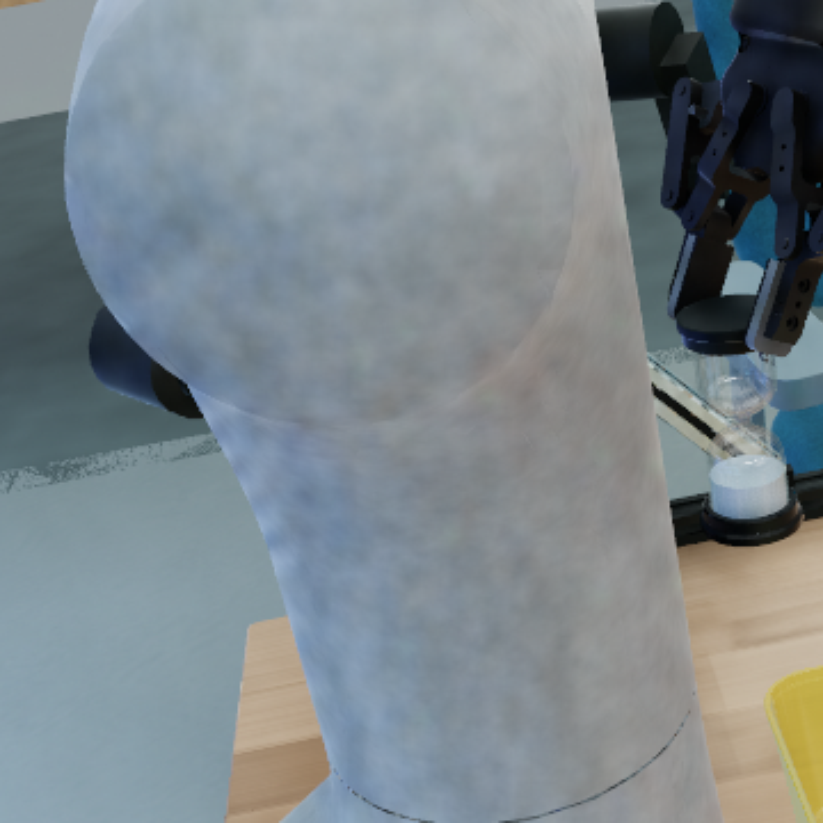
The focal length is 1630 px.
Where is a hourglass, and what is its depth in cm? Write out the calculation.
Position in the image: (739, 458)
Edge pixels: (725, 295), (754, 546)
Size in pixels = √((754 - 725)² + (546 - 295)²) = 253 px
Physical size ≈ 11.0 cm
Depth = focal length · physical size / size in pixels = 1630 · 11.0 / 253 = 70.9 cm
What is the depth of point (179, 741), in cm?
209.8
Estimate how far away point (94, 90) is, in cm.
28.6
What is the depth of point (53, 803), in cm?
202.5
